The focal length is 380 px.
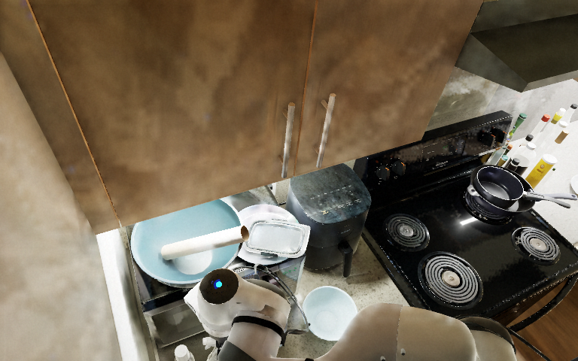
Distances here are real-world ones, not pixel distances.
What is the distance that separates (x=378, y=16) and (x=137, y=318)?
0.989 m

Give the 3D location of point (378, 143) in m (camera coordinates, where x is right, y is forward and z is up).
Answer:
(0.237, 1.001, 0.098)

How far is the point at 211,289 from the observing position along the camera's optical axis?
2.230 ft

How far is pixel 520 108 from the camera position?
1.845 m

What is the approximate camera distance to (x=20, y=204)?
0.395 metres

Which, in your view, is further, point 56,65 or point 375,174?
point 375,174

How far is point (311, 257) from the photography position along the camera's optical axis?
136.4cm

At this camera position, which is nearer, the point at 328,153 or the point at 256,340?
the point at 256,340

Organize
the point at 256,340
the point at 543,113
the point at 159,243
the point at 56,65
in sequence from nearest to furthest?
the point at 56,65 → the point at 256,340 → the point at 159,243 → the point at 543,113

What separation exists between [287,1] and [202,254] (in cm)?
75.9

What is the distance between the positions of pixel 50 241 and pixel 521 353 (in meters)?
2.509

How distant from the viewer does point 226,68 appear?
64.4 centimetres

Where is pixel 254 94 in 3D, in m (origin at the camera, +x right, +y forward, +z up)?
(-0.065, 0.709, 0.161)

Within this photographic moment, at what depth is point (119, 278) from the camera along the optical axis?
0.948 meters

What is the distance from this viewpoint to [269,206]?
4.078 ft

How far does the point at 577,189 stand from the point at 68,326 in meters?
2.178

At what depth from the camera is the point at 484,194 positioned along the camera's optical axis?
1602 millimetres
